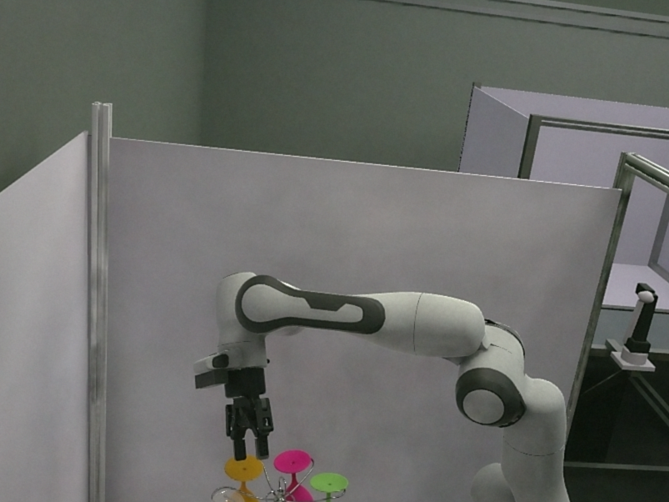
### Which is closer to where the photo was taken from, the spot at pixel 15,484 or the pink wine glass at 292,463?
the spot at pixel 15,484

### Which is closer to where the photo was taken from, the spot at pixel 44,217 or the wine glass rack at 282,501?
the spot at pixel 44,217

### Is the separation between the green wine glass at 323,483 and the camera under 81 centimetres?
no

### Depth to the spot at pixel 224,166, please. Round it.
144 centimetres

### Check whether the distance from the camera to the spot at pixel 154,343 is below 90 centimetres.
no

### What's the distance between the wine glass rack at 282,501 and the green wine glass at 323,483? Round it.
9 centimetres

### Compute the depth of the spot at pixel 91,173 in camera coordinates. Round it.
144 centimetres

